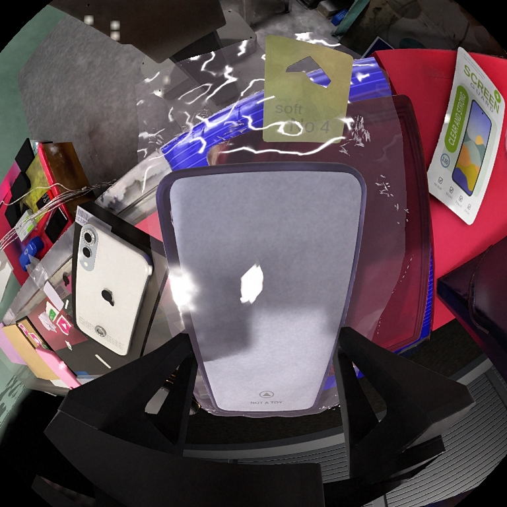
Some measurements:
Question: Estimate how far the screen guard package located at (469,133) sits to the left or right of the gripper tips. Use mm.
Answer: right: 183

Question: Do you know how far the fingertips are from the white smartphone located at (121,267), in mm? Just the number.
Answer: 124

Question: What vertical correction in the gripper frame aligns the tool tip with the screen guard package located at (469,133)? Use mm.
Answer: up: 135

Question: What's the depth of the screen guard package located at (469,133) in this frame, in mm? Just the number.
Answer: 109

